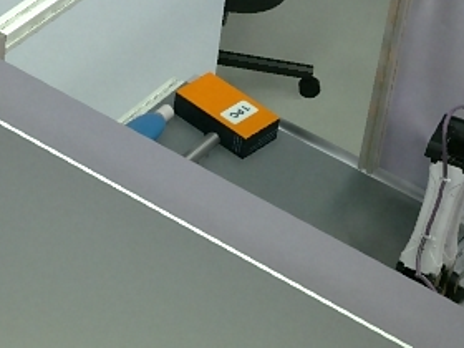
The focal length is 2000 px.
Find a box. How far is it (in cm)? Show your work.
Location: (242, 131)
Edges: (182, 86), (268, 143)
Apparent size = sqrt((268 - 182)^2 + (143 - 86)^2) = 103 px
Physical size: about 19.5 cm
Depth = focal length * physical size / apparent size = 2000 * 19.5 / 103 = 378.6 cm
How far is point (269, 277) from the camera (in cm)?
206.7
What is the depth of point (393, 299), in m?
2.122
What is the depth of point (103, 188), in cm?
216.6
